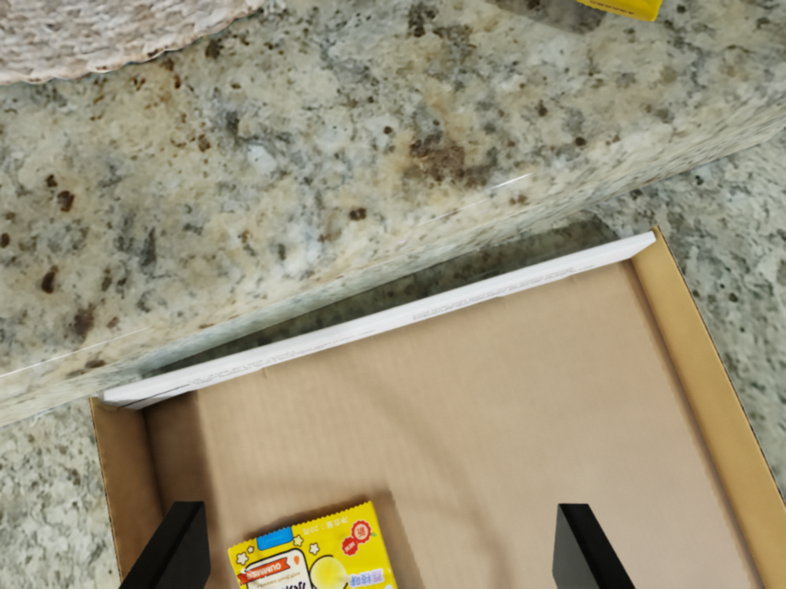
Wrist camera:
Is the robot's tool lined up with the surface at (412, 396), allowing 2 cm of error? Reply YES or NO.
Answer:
NO
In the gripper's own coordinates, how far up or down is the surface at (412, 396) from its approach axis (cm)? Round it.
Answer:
4 cm down
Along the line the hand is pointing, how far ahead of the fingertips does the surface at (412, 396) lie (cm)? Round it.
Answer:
16 cm
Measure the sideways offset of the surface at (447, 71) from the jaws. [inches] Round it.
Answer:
1 in to the right
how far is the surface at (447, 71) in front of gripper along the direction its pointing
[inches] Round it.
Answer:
4 in
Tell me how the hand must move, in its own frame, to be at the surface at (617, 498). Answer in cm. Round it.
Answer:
13 cm to the right / 9 cm down / 13 cm forward
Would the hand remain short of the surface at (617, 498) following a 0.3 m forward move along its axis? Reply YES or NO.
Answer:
NO
